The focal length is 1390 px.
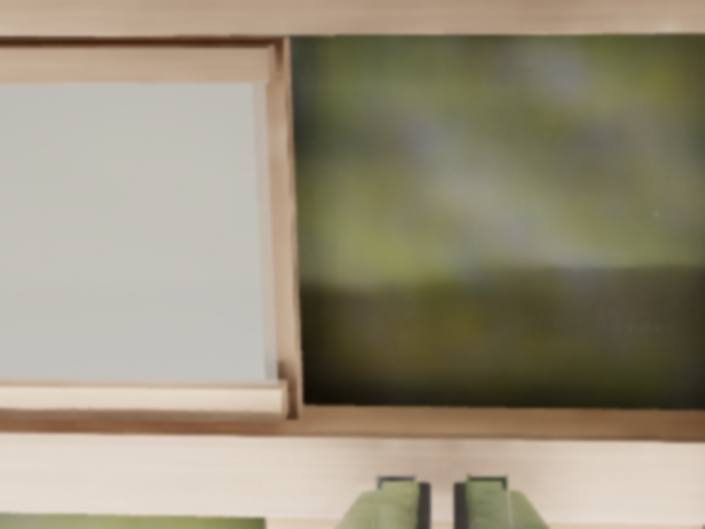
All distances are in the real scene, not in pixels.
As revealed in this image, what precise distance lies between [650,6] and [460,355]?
0.060 metres

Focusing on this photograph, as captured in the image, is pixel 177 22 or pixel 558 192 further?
pixel 558 192

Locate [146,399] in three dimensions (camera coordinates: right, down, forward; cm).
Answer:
(-2.7, 1.8, 18.6)

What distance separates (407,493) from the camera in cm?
16.0

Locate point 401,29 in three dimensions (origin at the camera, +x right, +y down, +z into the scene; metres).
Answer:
(0.006, -0.028, 0.167)

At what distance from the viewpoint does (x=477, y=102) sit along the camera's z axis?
0.190m

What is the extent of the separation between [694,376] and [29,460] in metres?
0.093

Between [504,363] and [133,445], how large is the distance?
5.4 cm

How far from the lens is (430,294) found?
0.197 meters

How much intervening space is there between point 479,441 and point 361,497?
0.023 metres

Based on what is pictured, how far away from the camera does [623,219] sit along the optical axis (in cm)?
19.3

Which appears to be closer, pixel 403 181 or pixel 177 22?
pixel 177 22

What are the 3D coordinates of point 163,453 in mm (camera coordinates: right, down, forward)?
(-25, 25, 184)

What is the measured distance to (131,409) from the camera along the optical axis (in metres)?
0.187

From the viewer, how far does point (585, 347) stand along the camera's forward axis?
198 millimetres

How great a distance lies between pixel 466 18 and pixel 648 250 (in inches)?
1.89

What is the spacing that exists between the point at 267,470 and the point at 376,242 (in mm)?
36

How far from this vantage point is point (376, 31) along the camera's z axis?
0.168m

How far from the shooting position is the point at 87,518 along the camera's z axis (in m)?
0.208

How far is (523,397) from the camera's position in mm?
200
